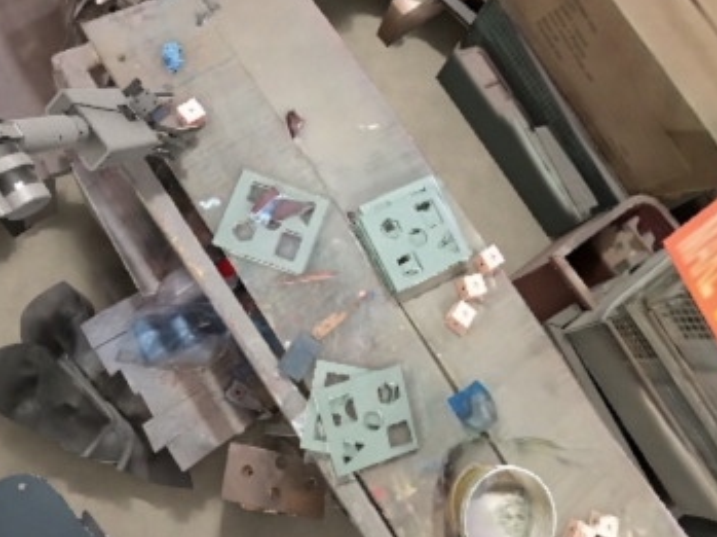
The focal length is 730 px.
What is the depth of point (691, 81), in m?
1.377
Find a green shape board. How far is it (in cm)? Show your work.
Pixel: (381, 451)
Edges: (324, 432), (410, 409)
Apparent size = sqrt((410 - 324)^2 + (432 - 409)^2) = 89 px
Actual size ≈ 12.3 cm
Depth = focal length * actual size / apparent size = 730 * 12.3 / 89 = 100.9 cm
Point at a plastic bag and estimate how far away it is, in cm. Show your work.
Pixel: (196, 342)
Edges: (172, 305), (172, 370)
Apparent size = 370 - 305 = 65 px
Actual size ≈ 11.4 cm
Depth = focal length * actual size / apparent size = 730 * 11.4 / 65 = 128.0 cm
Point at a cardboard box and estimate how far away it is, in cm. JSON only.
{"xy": [644, 7], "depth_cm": 138.4}
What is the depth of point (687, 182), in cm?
147.7
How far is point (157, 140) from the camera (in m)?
0.948
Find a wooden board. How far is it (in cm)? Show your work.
Pixel: (294, 490)
Edges: (226, 470), (326, 492)
Apparent size = sqrt((326 - 226)^2 + (492 - 470)^2) = 102 px
Actual size ≈ 17.5 cm
Depth = focal length * actual size / apparent size = 730 * 17.5 / 102 = 125.2 cm
